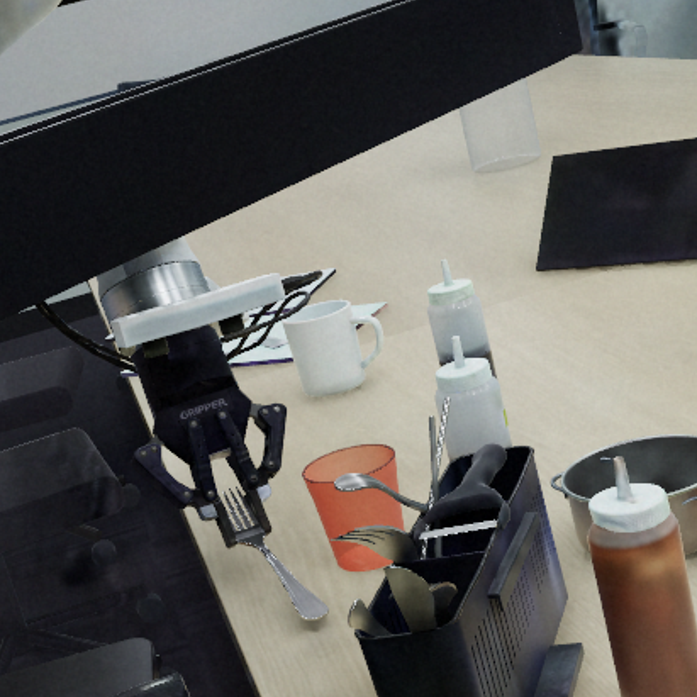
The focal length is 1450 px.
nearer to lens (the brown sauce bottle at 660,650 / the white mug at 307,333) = brown sauce bottle
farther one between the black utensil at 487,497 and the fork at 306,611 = fork
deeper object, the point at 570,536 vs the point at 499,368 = point at 499,368
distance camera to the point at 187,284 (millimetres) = 1179
